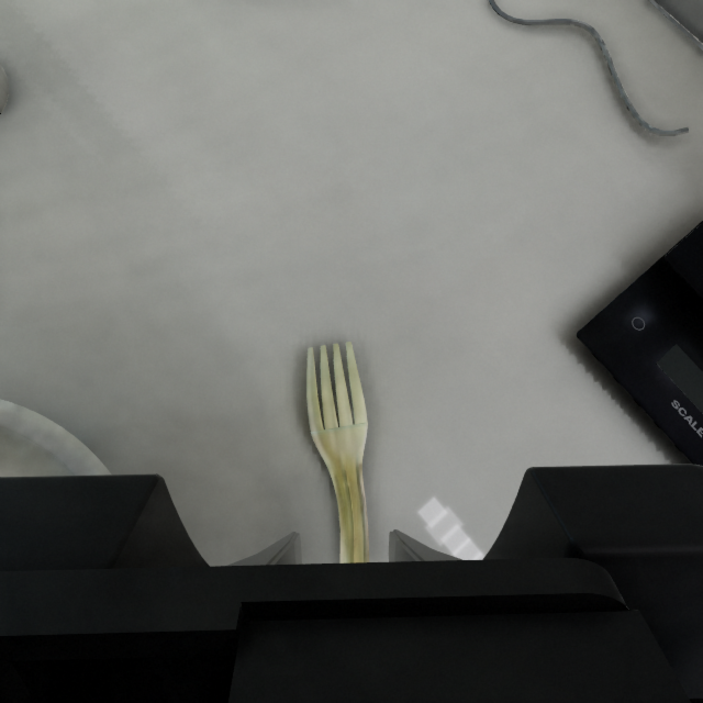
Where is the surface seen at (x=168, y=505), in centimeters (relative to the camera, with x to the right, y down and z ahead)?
(-1.9, 1.6, 5.0)

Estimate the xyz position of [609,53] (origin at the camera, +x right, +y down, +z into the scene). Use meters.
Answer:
(0.138, -0.160, 0.264)

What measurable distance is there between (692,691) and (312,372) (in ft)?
0.56

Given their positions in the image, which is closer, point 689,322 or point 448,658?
point 448,658

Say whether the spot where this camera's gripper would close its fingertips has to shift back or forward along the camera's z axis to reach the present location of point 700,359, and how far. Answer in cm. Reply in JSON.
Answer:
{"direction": "forward", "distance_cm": 6.4}

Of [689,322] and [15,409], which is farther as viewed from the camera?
[689,322]

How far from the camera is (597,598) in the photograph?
3.6 centimetres

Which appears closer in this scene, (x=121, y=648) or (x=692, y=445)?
(x=121, y=648)

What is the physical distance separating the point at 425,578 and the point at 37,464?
19.2 cm

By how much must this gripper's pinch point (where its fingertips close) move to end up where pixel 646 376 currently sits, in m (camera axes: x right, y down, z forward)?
(0.131, -0.049, 0.061)

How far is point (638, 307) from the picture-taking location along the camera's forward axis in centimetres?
22.2

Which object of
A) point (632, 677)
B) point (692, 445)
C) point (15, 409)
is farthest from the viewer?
point (692, 445)

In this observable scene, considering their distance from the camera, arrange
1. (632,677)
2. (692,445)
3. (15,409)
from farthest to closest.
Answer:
(692,445) → (15,409) → (632,677)

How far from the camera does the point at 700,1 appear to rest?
0.865ft

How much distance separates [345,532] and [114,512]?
0.17 meters

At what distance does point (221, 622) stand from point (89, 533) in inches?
0.62

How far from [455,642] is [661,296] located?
236 mm

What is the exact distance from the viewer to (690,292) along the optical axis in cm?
22.5

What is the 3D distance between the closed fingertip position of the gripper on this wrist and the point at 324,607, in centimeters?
12.5

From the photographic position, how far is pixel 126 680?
0.130ft

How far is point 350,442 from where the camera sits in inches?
8.11

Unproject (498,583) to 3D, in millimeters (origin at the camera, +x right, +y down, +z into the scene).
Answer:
(11, 17, 36)

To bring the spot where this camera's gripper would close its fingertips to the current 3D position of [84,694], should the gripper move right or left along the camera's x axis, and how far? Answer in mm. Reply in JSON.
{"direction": "left", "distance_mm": 20}

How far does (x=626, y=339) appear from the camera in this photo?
0.715ft

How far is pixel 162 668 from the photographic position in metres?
0.04

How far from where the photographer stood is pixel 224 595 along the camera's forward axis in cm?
3.5
